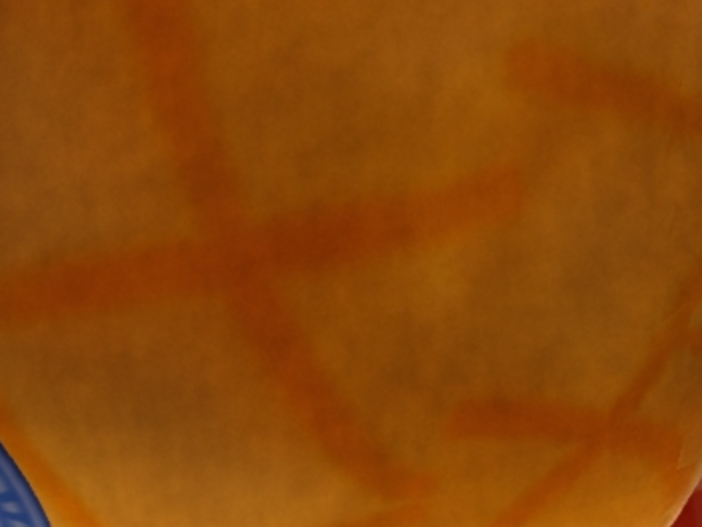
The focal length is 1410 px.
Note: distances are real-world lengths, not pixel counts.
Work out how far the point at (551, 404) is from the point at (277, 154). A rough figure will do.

2 centimeters.

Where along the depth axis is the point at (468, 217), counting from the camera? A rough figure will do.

8 centimeters.

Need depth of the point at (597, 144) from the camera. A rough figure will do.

8 centimeters.

